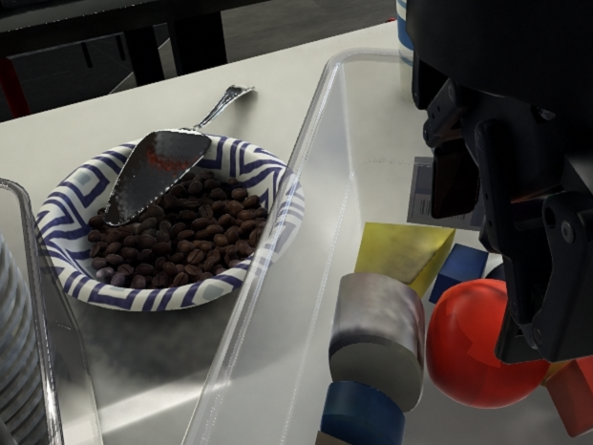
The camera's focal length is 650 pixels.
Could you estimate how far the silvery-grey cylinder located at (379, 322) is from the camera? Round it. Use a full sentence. Judging by eye, the silvery-grey cylinder located at (379, 322) is 28 centimetres from the camera.
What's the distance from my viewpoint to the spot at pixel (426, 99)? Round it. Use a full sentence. The z-distance from the camera to the spot at pixel (426, 99) is 28 centimetres.
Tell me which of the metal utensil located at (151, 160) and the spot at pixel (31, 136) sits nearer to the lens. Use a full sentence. Measured from the camera, the closer of the metal utensil located at (151, 160) and the spot at pixel (31, 136) is the metal utensil located at (151, 160).
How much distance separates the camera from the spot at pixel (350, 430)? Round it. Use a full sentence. Looking through the camera, the spot at pixel (350, 430) is about 27 centimetres away.
